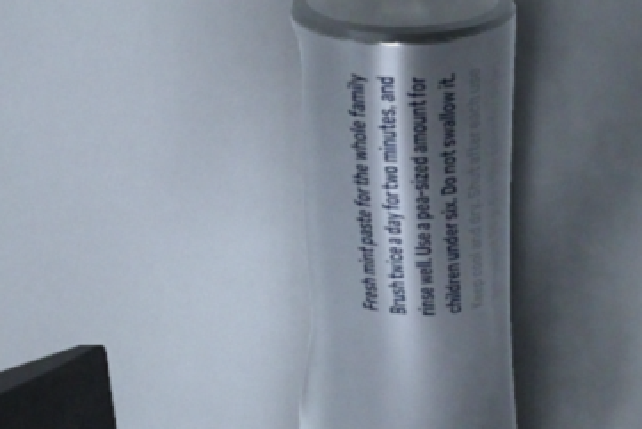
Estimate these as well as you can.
To reach point (194, 344), the hand has to go left.
For the fingertips to be even with the silver toothpaste tube at (383, 52), the arm must advance 0.039 metres.
The forward distance from the fingertips along the gripper's axis to point (582, 239) is 0.072 metres.
Along where the gripper points, the separation between its tips and point (194, 344) is 0.071 metres.
With respect to the gripper tips, the lateral displacement of the silver toothpaste tube at (383, 52) is 0.003 metres to the left.
